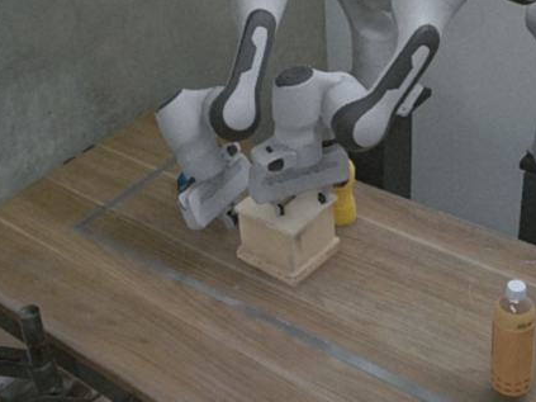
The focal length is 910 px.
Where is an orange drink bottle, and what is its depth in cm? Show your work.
Pixel: (520, 350)
Endpoints: (491, 344), (534, 346)
Size in pixels = sqrt((534 - 491)^2 + (346 - 344)^2) = 43 px
True size ≈ 6.5 cm
Distance = focal length * true size / size in pixels = 910 * 6.5 / 43 = 137.6 cm
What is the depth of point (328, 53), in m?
3.04
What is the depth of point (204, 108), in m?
1.79
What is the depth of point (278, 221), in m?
1.75
